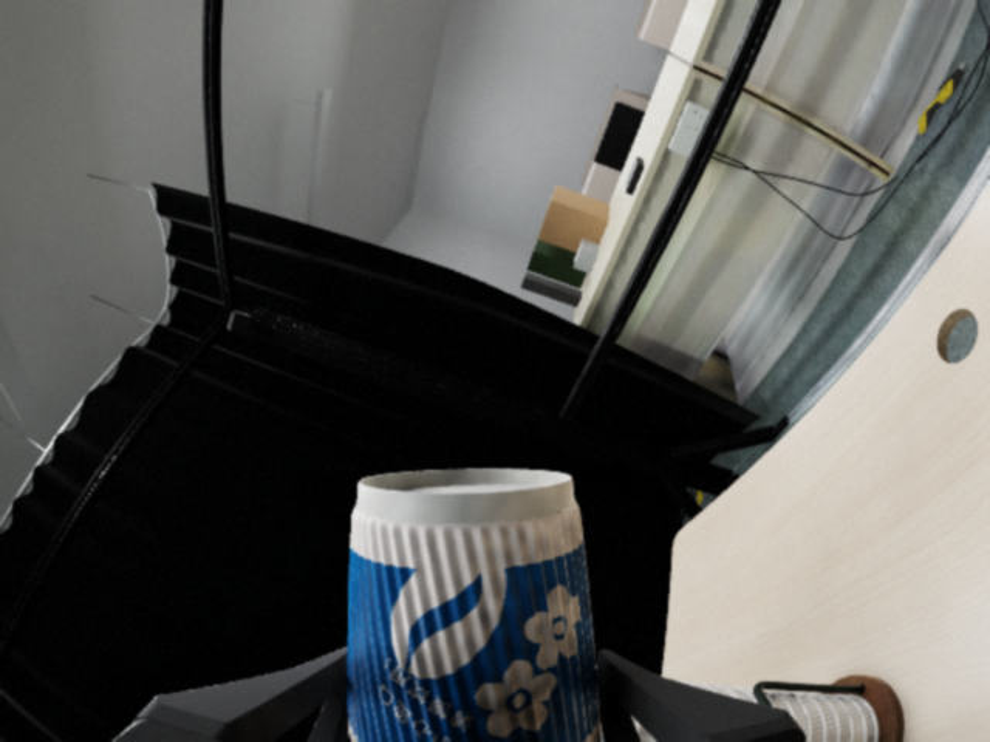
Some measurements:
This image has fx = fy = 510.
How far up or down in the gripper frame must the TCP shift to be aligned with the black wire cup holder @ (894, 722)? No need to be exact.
Down: 16 cm.

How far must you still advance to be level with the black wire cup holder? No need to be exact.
Roughly 7 cm.

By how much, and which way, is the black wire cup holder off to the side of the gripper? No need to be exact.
Right: 29 cm.

